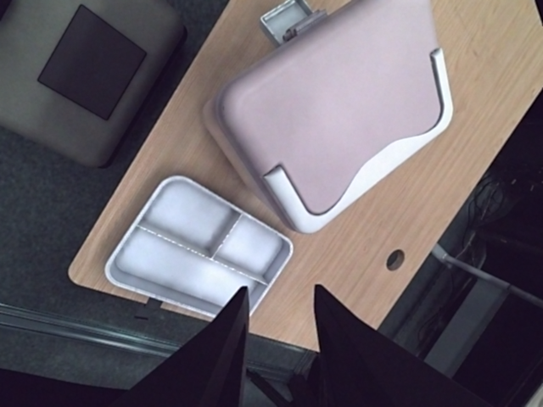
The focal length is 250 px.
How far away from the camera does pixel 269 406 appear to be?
1.463 meters

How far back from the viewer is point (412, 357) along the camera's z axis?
0.183ft

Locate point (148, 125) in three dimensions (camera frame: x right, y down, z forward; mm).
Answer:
(-414, -263, 830)

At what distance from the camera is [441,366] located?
4.718ft

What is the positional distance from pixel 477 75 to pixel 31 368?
62.73 inches

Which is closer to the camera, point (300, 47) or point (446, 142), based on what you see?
point (300, 47)

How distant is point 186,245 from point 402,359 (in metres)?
0.309

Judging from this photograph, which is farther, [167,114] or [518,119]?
[518,119]

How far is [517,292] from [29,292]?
6.989 ft

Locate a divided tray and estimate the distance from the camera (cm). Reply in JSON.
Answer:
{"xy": [200, 243], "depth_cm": 35.3}

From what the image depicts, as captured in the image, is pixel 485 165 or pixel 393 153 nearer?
pixel 393 153

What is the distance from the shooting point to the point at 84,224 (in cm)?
84.4

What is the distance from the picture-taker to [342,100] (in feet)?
0.672

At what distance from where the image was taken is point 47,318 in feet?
2.848

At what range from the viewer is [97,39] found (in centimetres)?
57.2

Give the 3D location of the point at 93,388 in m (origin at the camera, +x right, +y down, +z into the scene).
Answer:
(-0.728, 0.759, 1.013)

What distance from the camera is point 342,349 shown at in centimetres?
7.0

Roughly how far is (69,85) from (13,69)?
10.3 cm
